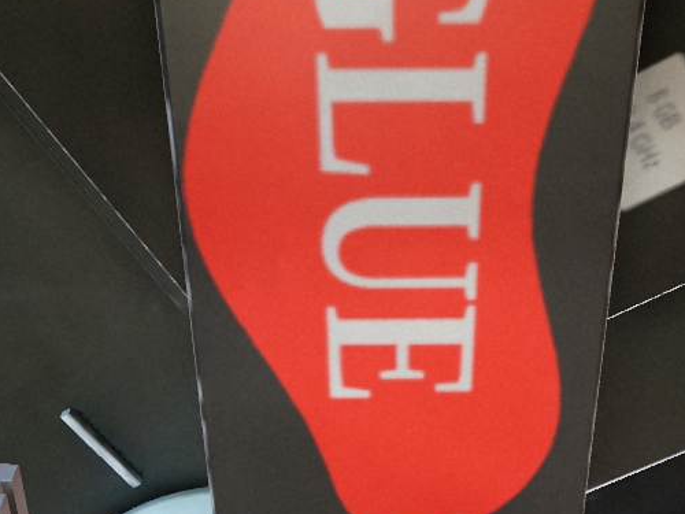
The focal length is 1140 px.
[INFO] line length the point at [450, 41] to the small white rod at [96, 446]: 153 millimetres
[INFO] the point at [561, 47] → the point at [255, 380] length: 58 millimetres
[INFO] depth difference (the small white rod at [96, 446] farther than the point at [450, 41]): 124 millimetres
